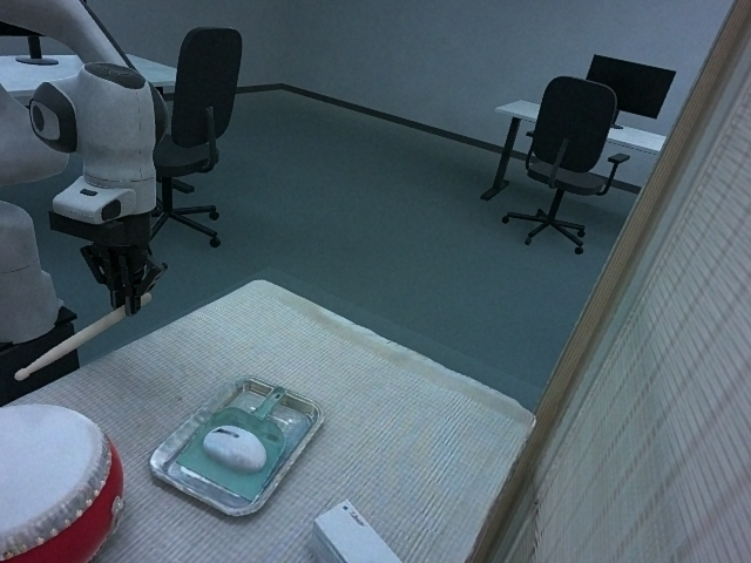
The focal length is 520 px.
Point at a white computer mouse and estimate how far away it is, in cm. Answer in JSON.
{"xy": [227, 446], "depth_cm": 78.4}
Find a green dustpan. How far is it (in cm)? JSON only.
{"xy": [193, 450], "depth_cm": 80.8}
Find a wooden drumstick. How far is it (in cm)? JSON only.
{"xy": [86, 334], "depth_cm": 71.4}
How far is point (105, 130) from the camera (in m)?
0.634
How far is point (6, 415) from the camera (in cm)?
65.3
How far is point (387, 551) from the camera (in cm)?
65.2
